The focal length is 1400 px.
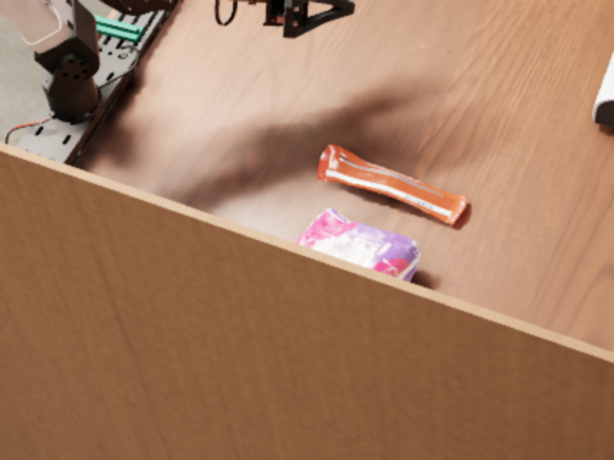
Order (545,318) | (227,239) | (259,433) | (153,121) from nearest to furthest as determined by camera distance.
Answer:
(227,239) → (259,433) → (545,318) → (153,121)

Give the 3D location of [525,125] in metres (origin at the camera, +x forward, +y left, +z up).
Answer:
(1.699, -0.266, 0.127)

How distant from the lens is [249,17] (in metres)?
1.85

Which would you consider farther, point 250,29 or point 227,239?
point 250,29

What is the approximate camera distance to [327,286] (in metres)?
0.67

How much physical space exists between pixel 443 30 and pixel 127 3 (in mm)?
441

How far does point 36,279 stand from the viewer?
2.663 feet

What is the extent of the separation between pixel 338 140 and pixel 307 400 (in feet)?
3.17

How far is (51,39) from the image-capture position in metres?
1.61

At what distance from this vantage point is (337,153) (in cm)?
168.9

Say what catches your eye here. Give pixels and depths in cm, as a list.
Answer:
- orange snack wrapper (397,183): 164.3 cm

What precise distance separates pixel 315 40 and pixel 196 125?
19.9 centimetres

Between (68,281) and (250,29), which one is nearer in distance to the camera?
(68,281)

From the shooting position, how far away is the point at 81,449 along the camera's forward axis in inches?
39.60

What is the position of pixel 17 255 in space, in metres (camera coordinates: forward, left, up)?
(0.797, 0.165, -0.014)

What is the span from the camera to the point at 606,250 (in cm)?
158.5

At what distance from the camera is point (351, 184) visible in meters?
1.66

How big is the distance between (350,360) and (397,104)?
3.461ft
